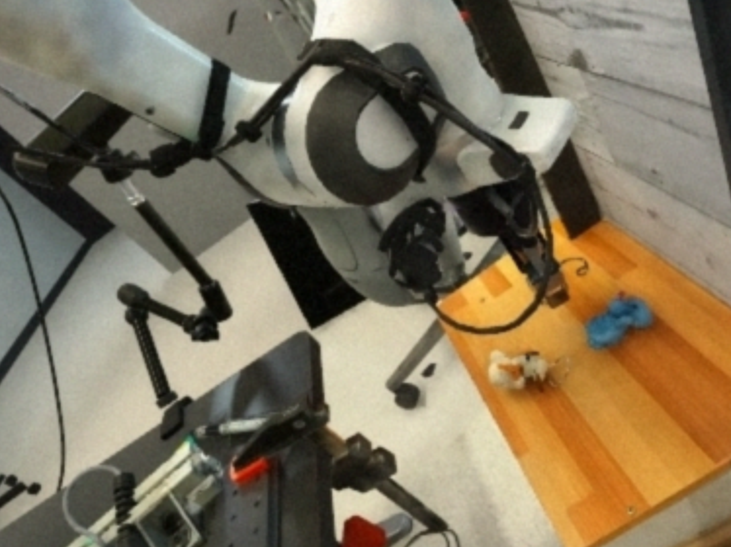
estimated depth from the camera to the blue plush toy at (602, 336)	52 cm
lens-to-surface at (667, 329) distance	51 cm
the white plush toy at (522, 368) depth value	56 cm
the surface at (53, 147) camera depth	46 cm
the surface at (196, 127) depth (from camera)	41 cm
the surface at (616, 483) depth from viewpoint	43 cm
